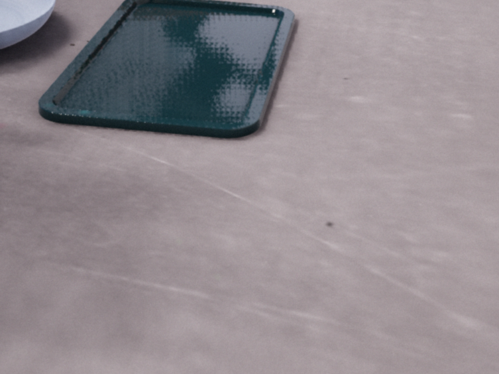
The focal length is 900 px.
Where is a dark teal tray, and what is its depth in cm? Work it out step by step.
Pixel: (176, 62)
Edge pixels: (76, 56), (277, 74)
Size in pixels = √((277 − 76)² + (74 − 56)²) = 202 px
Real size ≈ 16.5 cm
Distance = focal length × real size / size in pixels = 900 × 16.5 / 202 = 73.5 cm
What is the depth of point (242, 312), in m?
0.474
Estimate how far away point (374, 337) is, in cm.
46.3
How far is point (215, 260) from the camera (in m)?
0.512
